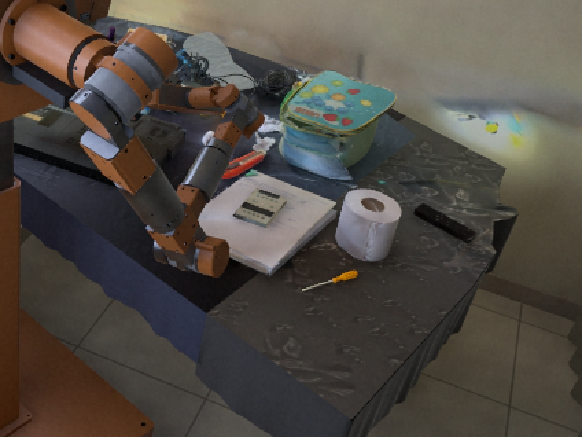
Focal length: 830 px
**Question:** how far is the spot at column 487, row 197 from the colourful lunch bag at column 338, row 96 in real life
**Answer:** They're about 0.42 m apart.

**Question:** What distance is the spot at column 512, row 213 from the camera at?
**Answer:** The spot at column 512, row 213 sits about 1.96 m away.

**Question:** Give the depth of the silver hard drive at column 265, row 202 relative to the camera.
**Answer:** 1.73 m.

**Question:** I'd like to know how much farther the black remote control at column 467, row 234 is than the spot at column 214, row 297 from where the camera is.
**Answer:** 0.29 m more distance.

**Question:** Now determine: the white toilet paper roll at column 358, row 235 or the colourful lunch bag at column 338, row 96, which is farther from the camera?
**Answer:** The more distant is the colourful lunch bag.

